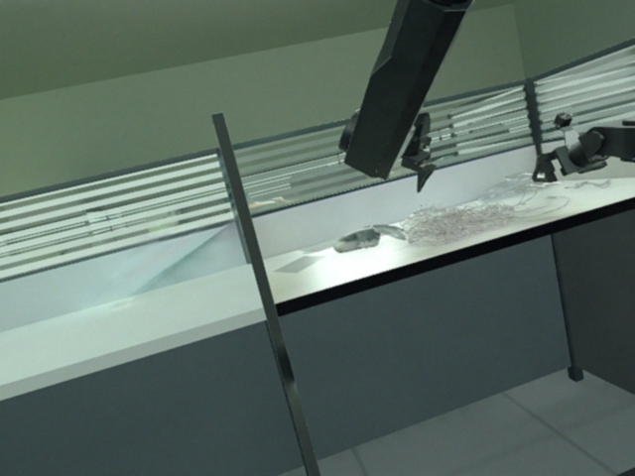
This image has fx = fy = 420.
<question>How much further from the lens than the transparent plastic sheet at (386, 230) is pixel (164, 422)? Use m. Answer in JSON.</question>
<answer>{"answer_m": 0.20}</answer>
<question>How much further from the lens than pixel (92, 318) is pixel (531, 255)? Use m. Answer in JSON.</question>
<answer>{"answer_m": 0.43}</answer>
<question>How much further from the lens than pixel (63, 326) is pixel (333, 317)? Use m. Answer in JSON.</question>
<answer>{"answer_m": 0.31}</answer>
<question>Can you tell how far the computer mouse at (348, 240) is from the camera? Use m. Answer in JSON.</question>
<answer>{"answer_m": 1.05}</answer>
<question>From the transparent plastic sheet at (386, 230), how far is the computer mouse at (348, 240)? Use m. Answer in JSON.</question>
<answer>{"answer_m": 0.10}</answer>
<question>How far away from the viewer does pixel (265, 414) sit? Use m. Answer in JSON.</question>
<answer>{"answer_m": 1.30}</answer>
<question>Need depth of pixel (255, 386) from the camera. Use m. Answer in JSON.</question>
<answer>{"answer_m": 1.29}</answer>
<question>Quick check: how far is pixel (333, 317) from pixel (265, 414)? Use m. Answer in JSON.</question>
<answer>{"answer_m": 0.37}</answer>
